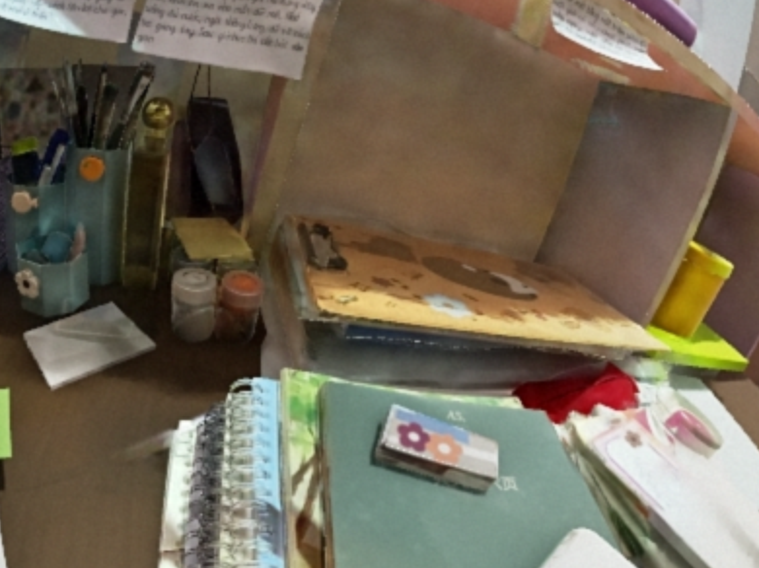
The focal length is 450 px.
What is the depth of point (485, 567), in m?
0.139
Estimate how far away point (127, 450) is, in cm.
21.2
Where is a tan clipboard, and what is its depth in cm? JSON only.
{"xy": [462, 296], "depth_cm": 32.6}
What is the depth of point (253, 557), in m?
0.142
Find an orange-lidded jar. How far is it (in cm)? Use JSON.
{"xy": [226, 327], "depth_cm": 31.5}
